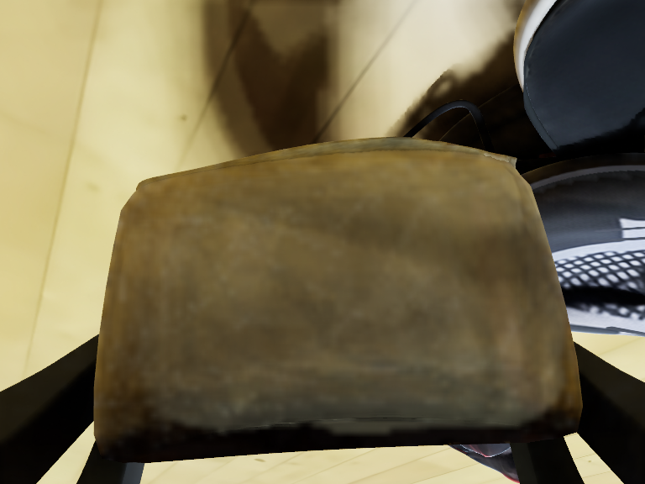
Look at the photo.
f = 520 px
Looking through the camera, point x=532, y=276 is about 6.4 cm away.
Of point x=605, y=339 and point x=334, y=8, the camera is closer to point x=334, y=8.
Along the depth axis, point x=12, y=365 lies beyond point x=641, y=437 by 53.9 cm.
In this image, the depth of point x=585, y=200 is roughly 19.3 cm.
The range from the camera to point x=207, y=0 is 23.8 cm.
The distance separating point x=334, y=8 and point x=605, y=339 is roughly 34.3 cm.
